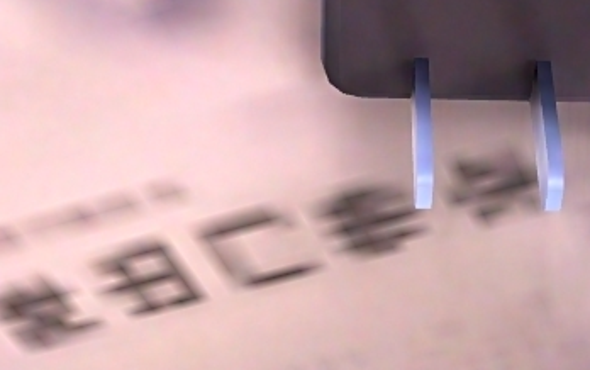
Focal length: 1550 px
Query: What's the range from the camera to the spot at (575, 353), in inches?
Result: Close to 9.4 in.
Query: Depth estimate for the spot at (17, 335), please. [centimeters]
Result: I'd say 23.8 cm.
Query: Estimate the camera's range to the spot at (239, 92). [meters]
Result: It's 0.201 m away.
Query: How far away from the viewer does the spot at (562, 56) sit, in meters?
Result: About 0.160 m from the camera.
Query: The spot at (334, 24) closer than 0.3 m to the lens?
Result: yes
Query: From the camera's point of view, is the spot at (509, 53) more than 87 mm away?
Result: yes
